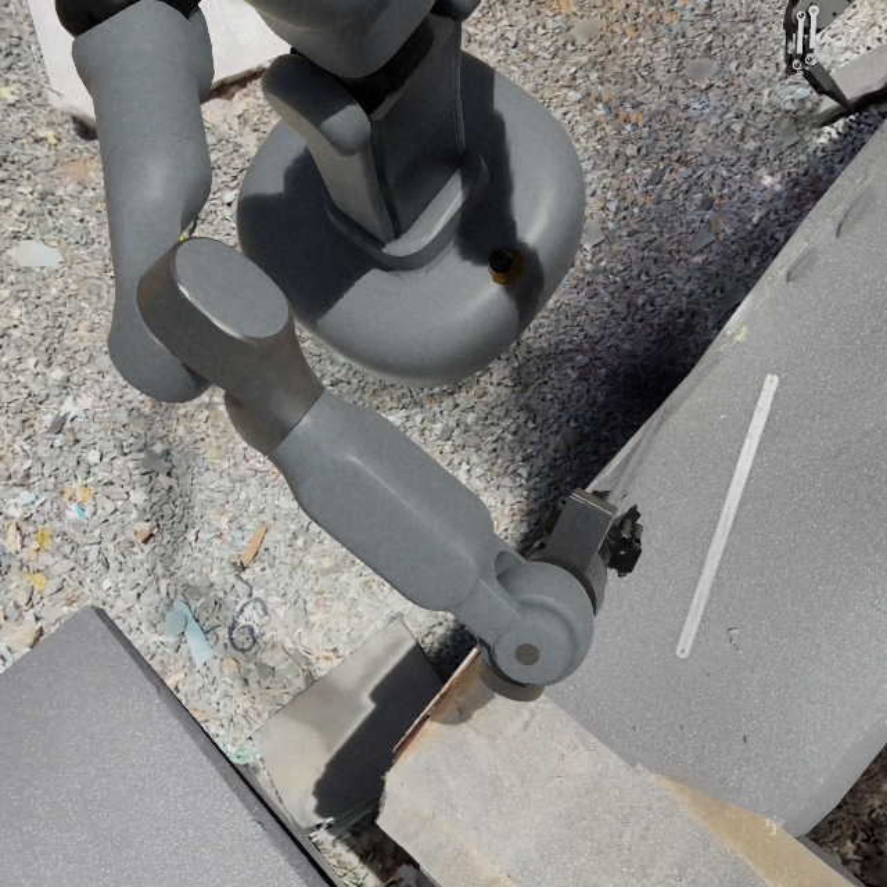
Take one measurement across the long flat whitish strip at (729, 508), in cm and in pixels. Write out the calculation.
Real size ≈ 30.7 cm
Edge pixels: (680, 658), (774, 374)
Size in the image = √((774 - 680)² + (658 - 374)²) = 299 px
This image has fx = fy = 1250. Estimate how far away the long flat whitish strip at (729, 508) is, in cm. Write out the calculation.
Depth = focal length × real size / size in the image = 1250 × 30.7 / 299 = 128.3 cm
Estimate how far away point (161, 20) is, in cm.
104.9
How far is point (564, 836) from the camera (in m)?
1.24
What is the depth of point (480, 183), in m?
2.05
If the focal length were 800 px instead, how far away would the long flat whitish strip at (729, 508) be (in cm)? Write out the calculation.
Depth = focal length × real size / size in the image = 800 × 30.7 / 299 = 82.1 cm
